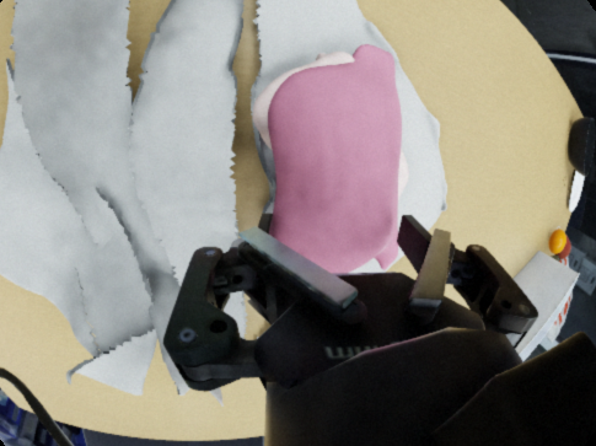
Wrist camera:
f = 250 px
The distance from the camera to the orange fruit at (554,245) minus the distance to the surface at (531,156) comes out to 15 cm.
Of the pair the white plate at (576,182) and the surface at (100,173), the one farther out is the white plate at (576,182).
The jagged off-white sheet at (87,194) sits 15 cm from the camera.
